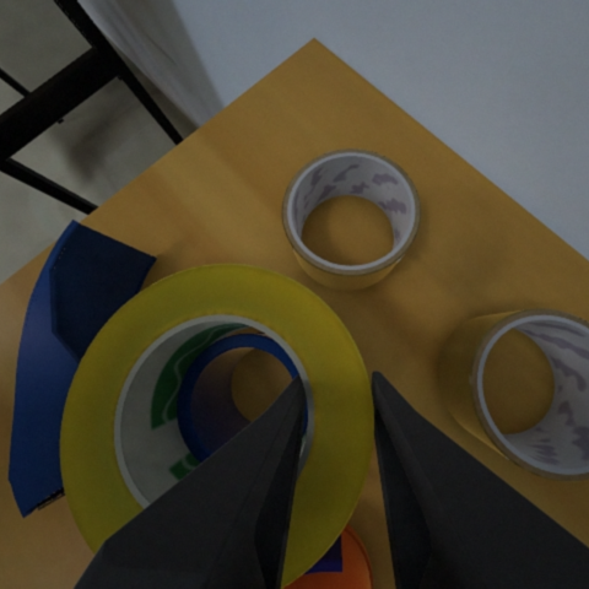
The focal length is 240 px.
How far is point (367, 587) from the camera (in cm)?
13.5
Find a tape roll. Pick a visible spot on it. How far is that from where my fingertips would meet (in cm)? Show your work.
Where the fingertips would meet: pixel (338, 384), depth ≈ 10.8 cm
Tape roll: pixel (561, 442), depth ≈ 14.5 cm
Ahead = object depth - fingertip depth = 14.5 - 10.8 = 3.7 cm
Right of the fingertips ≈ 13.8 cm
Down from the fingertips ≈ 5.0 cm
Straight-line distance = sqrt(ahead^2 + right^2 + down^2) = sqrt(3.7^2 + 13.8^2 + 5.0^2) = 15.1 cm
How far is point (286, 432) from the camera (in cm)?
7.2
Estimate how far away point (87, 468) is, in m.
0.10
